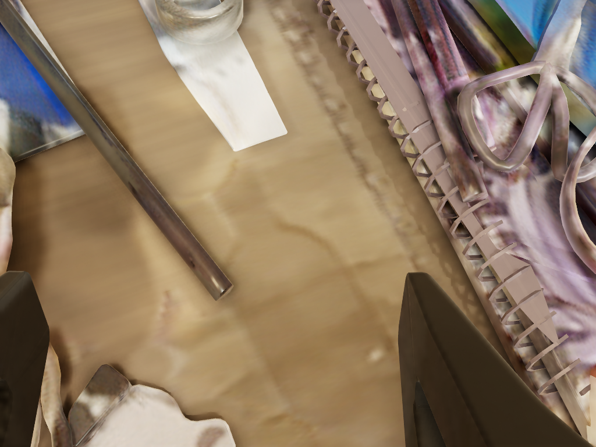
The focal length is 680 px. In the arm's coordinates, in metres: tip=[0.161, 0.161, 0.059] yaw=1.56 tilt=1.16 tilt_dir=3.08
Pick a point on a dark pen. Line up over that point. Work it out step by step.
Dark pen: at (201, 259)
Going straight down, the gripper lands at: (222, 433)
Gap right in the picture ≈ -0.010 m
Gap up in the picture ≈ 0.055 m
Picture right, in the arm's axes = (cos(yaw), sin(yaw)) = (cos(1.56), sin(1.56)) = (0.011, 1.000)
Picture up, in the arm's axes = (-sin(yaw), cos(yaw)) = (-1.000, 0.011)
Move = gap right · picture right + gap up · picture up = -0.010 · (0.011, 1.000) + 0.055 · (-1.000, 0.011) = (-0.055, -0.009) m
Target = tip + move = (0.161, 0.161) + (-0.055, -0.009) = (0.106, 0.152) m
Length of the move = √((-0.055)² + (-0.009)²) = 0.056 m
Lined up before moving (within 0.02 m)? 0.056 ≥ 0.02, so no
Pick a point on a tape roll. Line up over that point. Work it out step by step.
Tape roll: at (213, 27)
Going straight down, the gripper lands at: (222, 433)
Gap right in the picture ≈ -0.011 m
Gap up in the picture ≈ 0.154 m
Picture right, in the arm's axes = (cos(yaw), sin(yaw)) = (cos(1.56), sin(1.56)) = (0.011, 1.000)
Picture up, in the arm's axes = (-sin(yaw), cos(yaw)) = (-1.000, 0.011)
Move = gap right · picture right + gap up · picture up = -0.011 · (0.011, 1.000) + 0.154 · (-1.000, 0.011) = (-0.154, -0.009) m
Target = tip + move = (0.161, 0.161) + (-0.154, -0.009) = (0.007, 0.152) m
Length of the move = √((-0.154)² + (-0.009)²) = 0.154 m
Lined up before moving (within 0.02 m)? 0.154 ≥ 0.02, so no
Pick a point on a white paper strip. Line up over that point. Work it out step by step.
White paper strip: at (229, 96)
Going straight down, the gripper lands at: (222, 433)
Gap right in the picture ≈ -0.003 m
Gap up in the picture ≈ 0.128 m
Picture right, in the arm's axes = (cos(yaw), sin(yaw)) = (cos(1.56), sin(1.56)) = (0.011, 1.000)
Picture up, in the arm's axes = (-sin(yaw), cos(yaw)) = (-1.000, 0.011)
Move = gap right · picture right + gap up · picture up = -0.003 · (0.011, 1.000) + 0.128 · (-1.000, 0.011) = (-0.128, -0.002) m
Target = tip + move = (0.161, 0.161) + (-0.128, -0.002) = (0.033, 0.159) m
Length of the move = √((-0.128)² + (-0.002)²) = 0.128 m
Lined up before moving (within 0.02 m)? 0.128 ≥ 0.02, so no
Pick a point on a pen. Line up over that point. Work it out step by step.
Pen: at (456, 149)
Going straight down, the gripper lands at: (222, 433)
Gap right in the picture ≈ 0.075 m
Gap up in the picture ≈ 0.091 m
Picture right, in the arm's axes = (cos(yaw), sin(yaw)) = (cos(1.56), sin(1.56)) = (0.011, 1.000)
Picture up, in the arm's axes = (-sin(yaw), cos(yaw)) = (-1.000, 0.011)
Move = gap right · picture right + gap up · picture up = 0.075 · (0.011, 1.000) + 0.091 · (-1.000, 0.011) = (-0.090, 0.076) m
Target = tip + move = (0.161, 0.161) + (-0.090, 0.076) = (0.071, 0.237) m
Length of the move = √((-0.090)² + 0.076²) = 0.118 m
Lined up before moving (within 0.02 m)? 0.118 ≥ 0.02, so no
